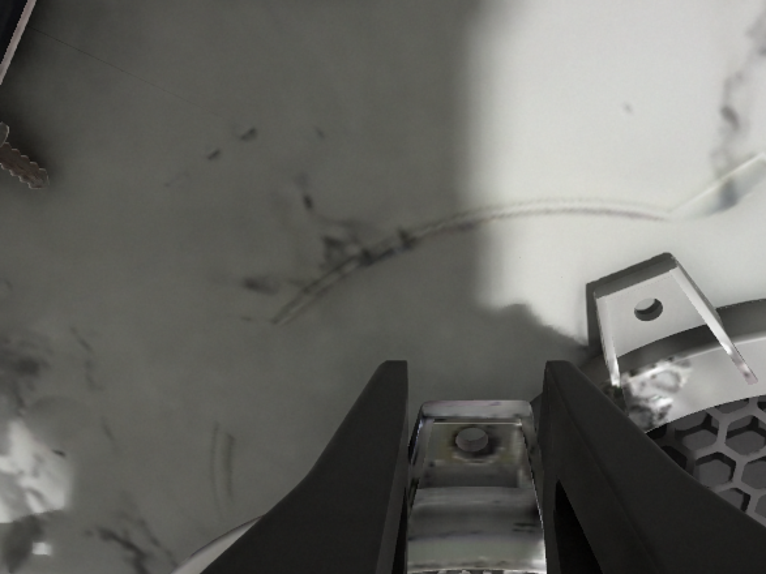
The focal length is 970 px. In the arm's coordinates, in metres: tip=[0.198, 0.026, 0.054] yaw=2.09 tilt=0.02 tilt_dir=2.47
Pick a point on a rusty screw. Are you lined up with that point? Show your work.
Rusty screw: pixel (11, 155)
Going straight down, the gripper lands at: (461, 268)
Offset right in the picture ~ -0.061 m
Offset up in the picture ~ 0.021 m
Picture right, in the arm's axes = (cos(yaw), sin(yaw)) = (cos(2.09), sin(2.09)) = (-0.496, 0.868)
Picture up, in the arm's axes = (-sin(yaw), cos(yaw)) = (-0.868, -0.496)
Move = offset right * picture right + offset up * picture up = -0.061 * (-0.496, 0.868) + 0.021 * (-0.868, -0.496) = (0.012, -0.063) m
Goal = tip + move = (0.198, 0.026) + (0.012, -0.063) = (0.210, -0.037) m
Length of the move = sqrt(0.012**2 + (-0.063)**2) = 0.064 m
Lined up (within 0.02 m)? 0.064 >= 0.02, so no
